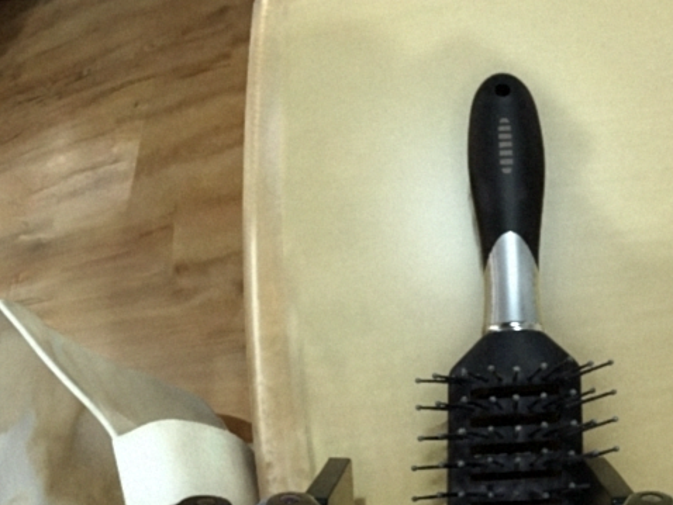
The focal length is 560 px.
For the black hair brush at <507, 251> versus pixel <334, 469>, the deeper object is the black hair brush at <507, 251>.
Pixel <516, 55> and pixel <138, 346> differ in depth, and the closer of them is pixel <516, 55>.
In camera coordinates, pixel <566, 238> has a depth of 19.8 centimeters.
Along the camera's viewing axis, pixel <220, 78> is 131.9 centimeters out.
Between pixel <44, 283> and pixel <299, 183>, the one closer to the camera is pixel <299, 183>.
The straight-line distance between pixel <299, 183> and the black hair brush at <507, 251> is 9.4 centimeters.
